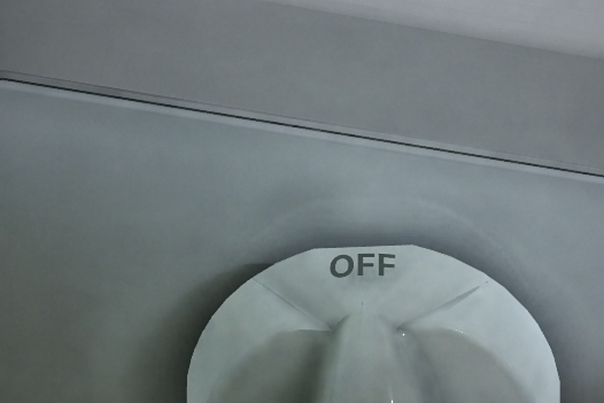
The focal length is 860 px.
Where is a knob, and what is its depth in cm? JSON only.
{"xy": [374, 392], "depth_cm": 11.6}
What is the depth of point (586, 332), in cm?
14.7
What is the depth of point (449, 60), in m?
0.13
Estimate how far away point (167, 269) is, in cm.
14.3
